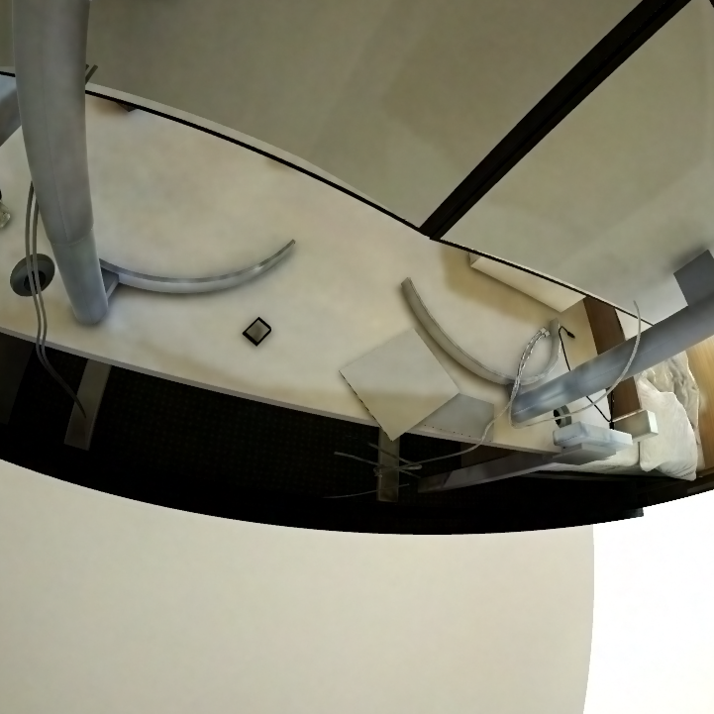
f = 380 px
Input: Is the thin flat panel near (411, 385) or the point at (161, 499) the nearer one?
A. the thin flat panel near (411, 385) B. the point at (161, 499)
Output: A
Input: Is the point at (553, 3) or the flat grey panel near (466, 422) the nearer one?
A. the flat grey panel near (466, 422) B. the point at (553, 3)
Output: B
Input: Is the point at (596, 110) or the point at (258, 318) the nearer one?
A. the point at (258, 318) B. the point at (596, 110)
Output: B
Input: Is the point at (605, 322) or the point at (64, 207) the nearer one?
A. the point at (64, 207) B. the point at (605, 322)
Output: A
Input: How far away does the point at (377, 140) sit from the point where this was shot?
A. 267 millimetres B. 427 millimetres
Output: A
